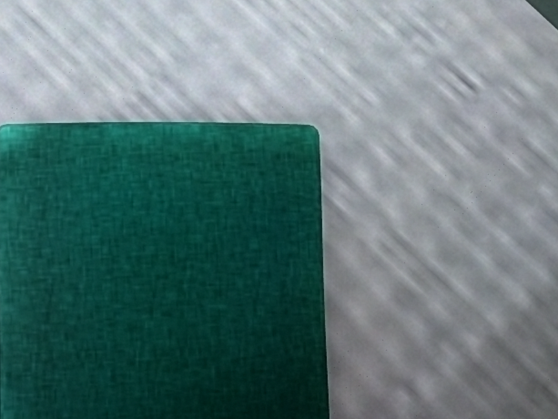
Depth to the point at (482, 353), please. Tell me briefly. Close to 17.5 centimeters.
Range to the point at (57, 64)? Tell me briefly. The camera is 18.0 centimeters from the point at (57, 64).
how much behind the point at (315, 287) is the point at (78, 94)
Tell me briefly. About 3.8 centimeters further away.
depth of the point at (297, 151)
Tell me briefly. Roughly 14.8 centimeters from the viewpoint.
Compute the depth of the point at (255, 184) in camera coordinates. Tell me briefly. 14.5 centimeters, roughly.
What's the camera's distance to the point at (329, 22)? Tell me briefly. The camera is 19.5 centimeters from the point at (329, 22).
